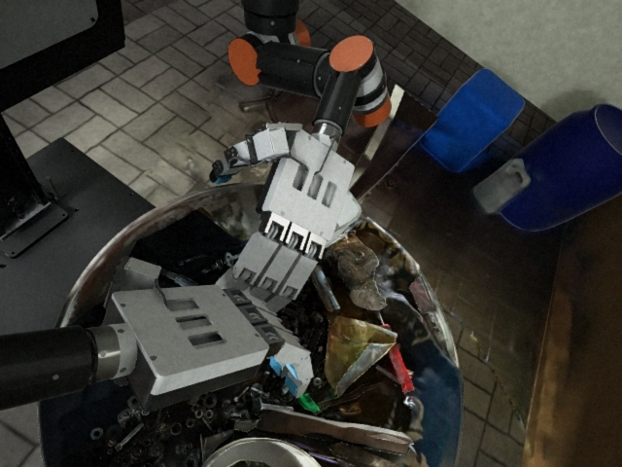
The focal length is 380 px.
Based on this photo, what's the distance between the crumpled yellowish wrapper at (365, 342) and the long brown strip at (388, 441)?
Options: 4.4 centimetres | 6.3 centimetres | 9.2 centimetres | 13.4 centimetres

13.4 centimetres

camera distance: the long brown strip at (388, 441) less than the surface at (362, 223)?
Options: Yes | No

Yes

For this image, is the crumpled yellowish wrapper at (365, 342) less than 20 centimetres away from the camera?
Options: No | Yes

No

What is the depth value of the red tube at (406, 381)?
Options: 31.6 centimetres | 56.3 centimetres

56.3 centimetres

what is distance of the surface at (91, 190) to the camera
Options: 285.1 centimetres | 110.0 centimetres | 459.0 centimetres | 177.1 centimetres

110.0 centimetres

What distance separates the surface at (78, 403) from the camera?
Options: 44.0 centimetres | 10.0 centimetres | 4.7 centimetres | 20.9 centimetres

44.0 centimetres

What's the camera depth reading for the surface at (362, 314)?
Options: 91.4 centimetres | 61.2 centimetres

61.2 centimetres

